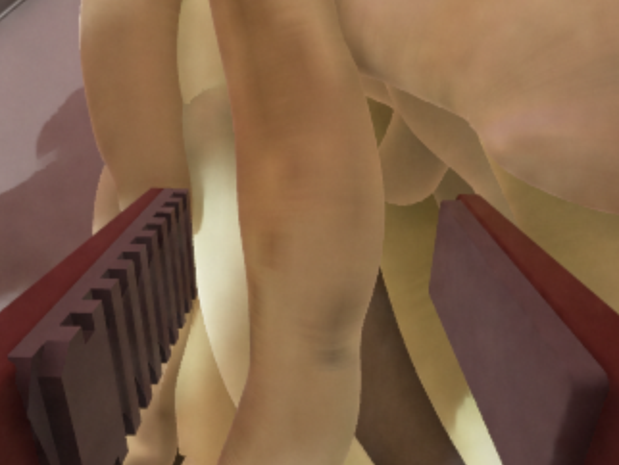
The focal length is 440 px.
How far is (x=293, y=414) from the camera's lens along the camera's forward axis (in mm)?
82

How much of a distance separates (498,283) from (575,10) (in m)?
0.032

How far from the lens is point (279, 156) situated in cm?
7.5

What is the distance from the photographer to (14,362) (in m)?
0.036

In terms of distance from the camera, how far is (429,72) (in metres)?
0.062

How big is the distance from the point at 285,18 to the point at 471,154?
42 mm

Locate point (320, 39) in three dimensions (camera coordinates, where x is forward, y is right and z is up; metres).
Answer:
(0.073, 0.002, 0.033)

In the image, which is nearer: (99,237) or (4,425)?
(4,425)

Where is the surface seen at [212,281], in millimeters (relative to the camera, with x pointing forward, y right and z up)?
(101, -22, -10)

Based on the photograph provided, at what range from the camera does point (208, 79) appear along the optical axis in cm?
9.5

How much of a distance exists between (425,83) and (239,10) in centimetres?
3.6

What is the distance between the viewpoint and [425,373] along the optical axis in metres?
0.104

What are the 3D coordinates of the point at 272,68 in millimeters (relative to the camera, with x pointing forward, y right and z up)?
(74, -6, 29)

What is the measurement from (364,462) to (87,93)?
0.354 ft

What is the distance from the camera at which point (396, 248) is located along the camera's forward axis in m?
0.114

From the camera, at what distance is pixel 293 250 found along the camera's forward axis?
0.244ft

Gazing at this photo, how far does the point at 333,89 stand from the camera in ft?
0.241

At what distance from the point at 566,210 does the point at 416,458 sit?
7.7 centimetres

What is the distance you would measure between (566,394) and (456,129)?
0.186 feet
